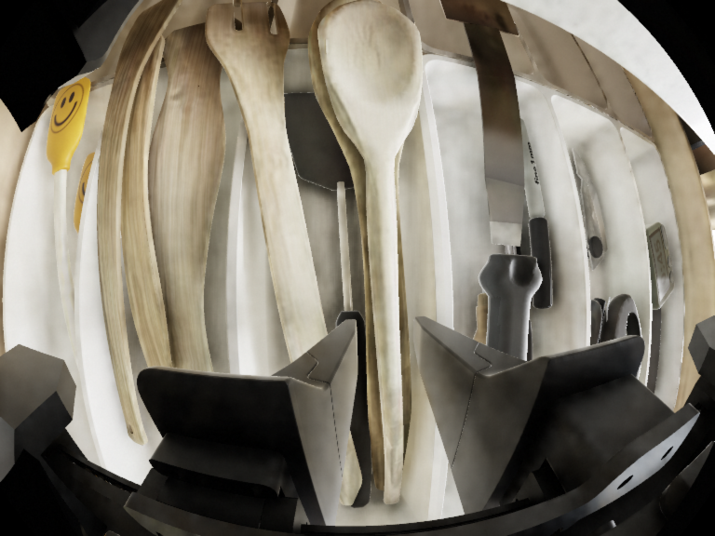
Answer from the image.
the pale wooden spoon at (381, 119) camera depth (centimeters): 11.2
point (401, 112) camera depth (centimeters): 11.2
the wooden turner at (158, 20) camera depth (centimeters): 10.0
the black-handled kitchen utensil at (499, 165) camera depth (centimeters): 14.5
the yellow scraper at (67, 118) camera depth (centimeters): 10.1
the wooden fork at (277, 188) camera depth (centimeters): 11.6
